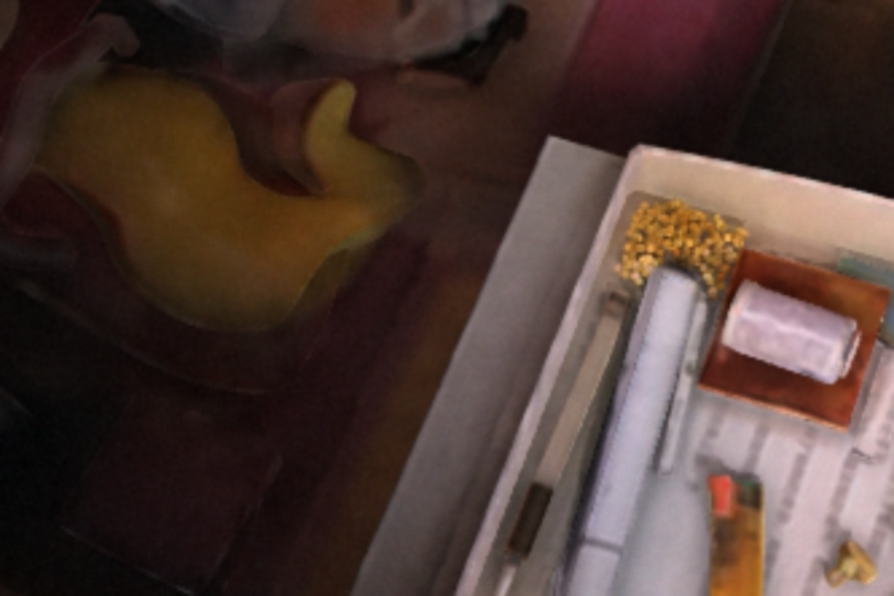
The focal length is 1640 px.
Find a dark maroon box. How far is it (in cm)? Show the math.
Pixel: (170, 530)
Edge pixels: (124, 563), (214, 419)
Size in pixels = √((214 − 124)² + (563 − 419)²) = 170 px
Physical size ≈ 9.5 cm
Depth = focal length × physical size ÷ size in pixels = 1640 × 9.5 ÷ 170 = 91.6 cm
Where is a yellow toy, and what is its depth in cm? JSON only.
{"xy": [218, 191], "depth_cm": 92.8}
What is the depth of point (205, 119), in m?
0.94
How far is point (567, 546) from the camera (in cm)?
62.7
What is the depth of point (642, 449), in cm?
63.5
